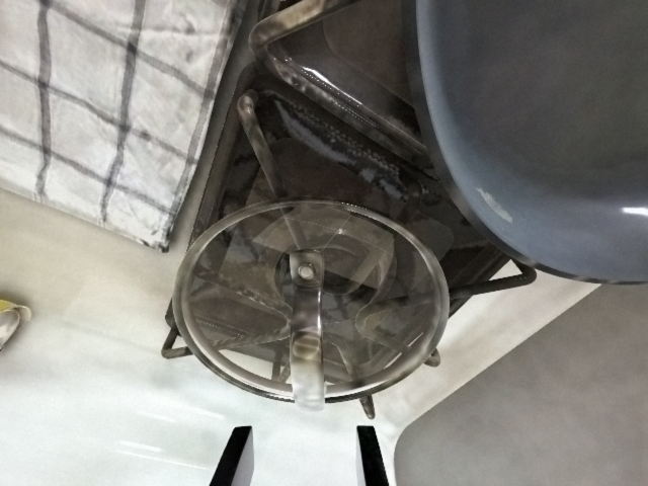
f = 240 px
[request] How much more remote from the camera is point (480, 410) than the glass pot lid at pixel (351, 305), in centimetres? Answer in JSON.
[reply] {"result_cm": 12}
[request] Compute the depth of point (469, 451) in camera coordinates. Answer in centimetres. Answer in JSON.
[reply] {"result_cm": 24}
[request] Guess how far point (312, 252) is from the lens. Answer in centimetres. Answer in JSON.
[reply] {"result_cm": 11}
